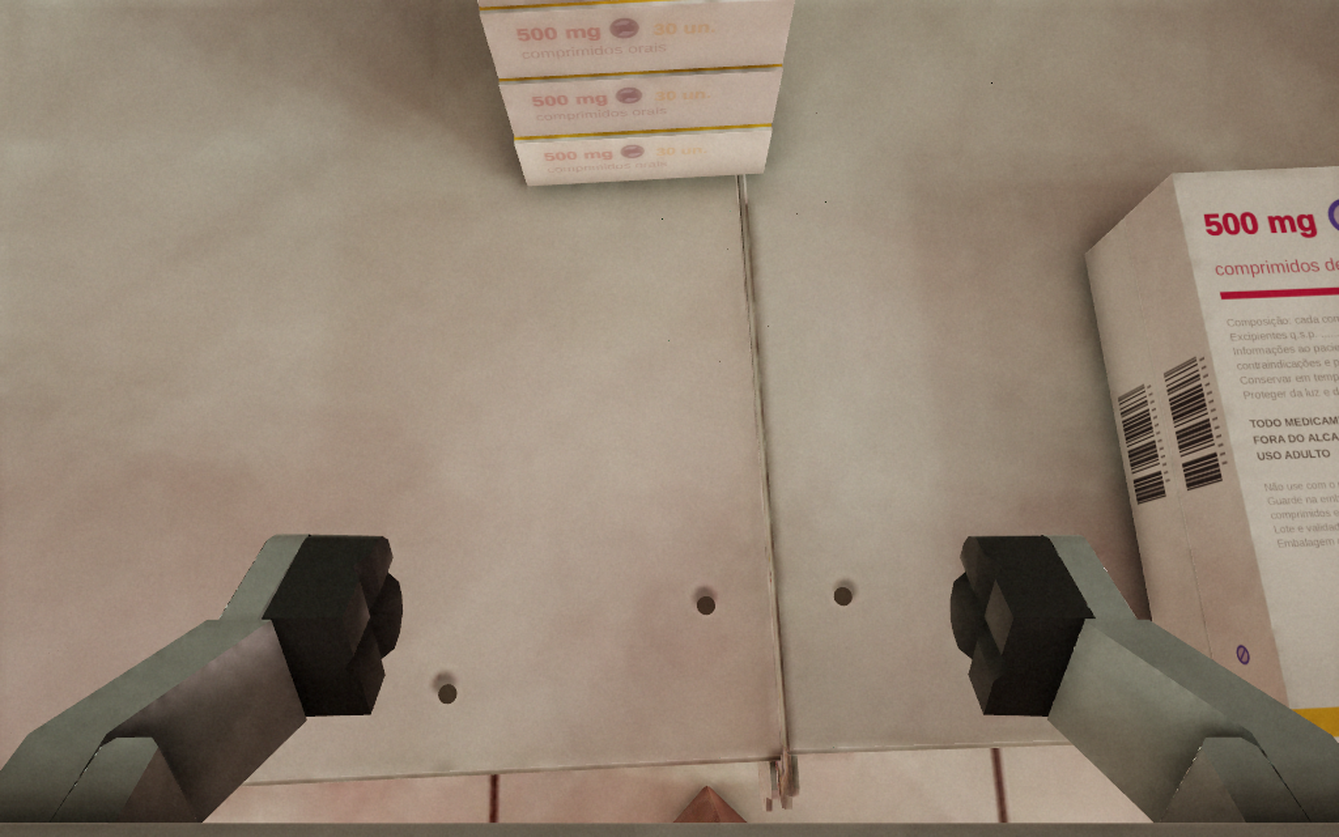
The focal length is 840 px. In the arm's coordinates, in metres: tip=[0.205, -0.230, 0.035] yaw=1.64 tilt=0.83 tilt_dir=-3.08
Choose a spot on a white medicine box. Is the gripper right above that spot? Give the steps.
White medicine box: pixel (646, 89)
Going straight down, the gripper lands at: (673, 597)
Error right in the image ≈ -0.007 m
Error up in the image ≈ 0.122 m
Image right, in the arm's axes = (cos(yaw), sin(yaw)) = (cos(1.64), sin(1.64)) = (-0.069, 0.998)
Image up, in the arm's axes = (-sin(yaw), cos(yaw)) = (-0.998, -0.069)
Move = error right × image right + error up × image up = -0.007 × (-0.069, 0.998) + 0.122 × (-0.998, -0.069) = (-0.121, -0.015) m
New position = tip + move = (0.205, -0.230) + (-0.121, -0.015) = (0.084, -0.245) m
Length of the move = √((-0.121)² + (-0.015)²) = 0.122 m
Lined up (within 0.02 m)? 0.122 ≥ 0.02, so no
